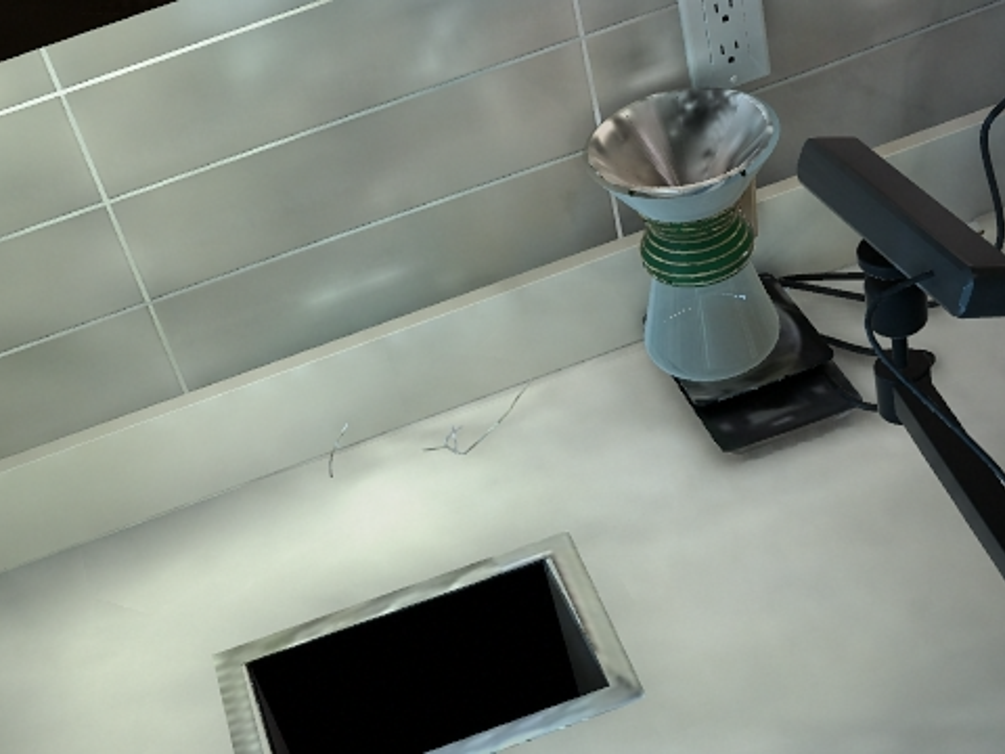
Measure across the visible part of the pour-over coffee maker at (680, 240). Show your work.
True span ≈ 24.0 cm
Edges: (680, 87), (680, 376)
Span in the image = 376 - 87 = 289 px
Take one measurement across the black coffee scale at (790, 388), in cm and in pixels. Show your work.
True span ≈ 13.1 cm
Edges: (699, 419), (822, 337)
Span in the image = √((822 - 699)² + (419 - 337)²) = 148 px
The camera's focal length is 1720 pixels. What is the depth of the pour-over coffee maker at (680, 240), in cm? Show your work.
Depth = focal length · true span / span in the image = 1720 · 24.0 / 289 = 142.8 cm
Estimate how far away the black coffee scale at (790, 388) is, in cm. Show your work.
Depth = focal length · true span / span in the image = 1720 · 13.1 / 148 = 152.2 cm
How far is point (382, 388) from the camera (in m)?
1.524
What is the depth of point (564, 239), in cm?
150.3
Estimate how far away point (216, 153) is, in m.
1.370
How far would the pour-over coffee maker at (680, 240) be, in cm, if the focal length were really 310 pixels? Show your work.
Depth = focal length · true span / span in the image = 310 · 24.0 / 289 = 25.7 cm
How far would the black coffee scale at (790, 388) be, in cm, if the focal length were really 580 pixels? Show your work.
Depth = focal length · true span / span in the image = 580 · 13.1 / 148 = 51.3 cm
